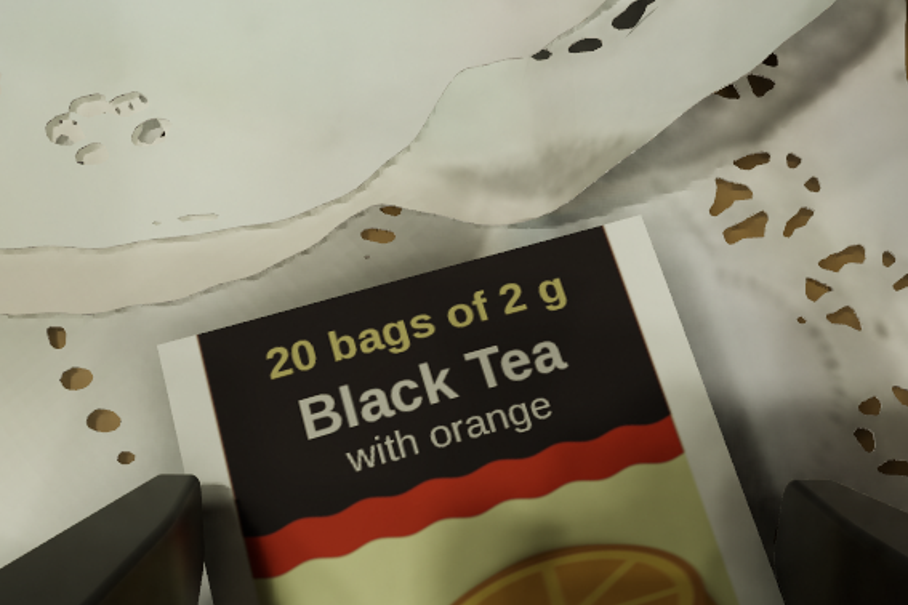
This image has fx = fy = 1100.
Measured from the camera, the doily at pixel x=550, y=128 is 12.9 cm away.
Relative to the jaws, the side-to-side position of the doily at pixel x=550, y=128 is 1.0 cm to the right.
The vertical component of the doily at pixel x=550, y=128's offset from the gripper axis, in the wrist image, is 3.5 cm up.
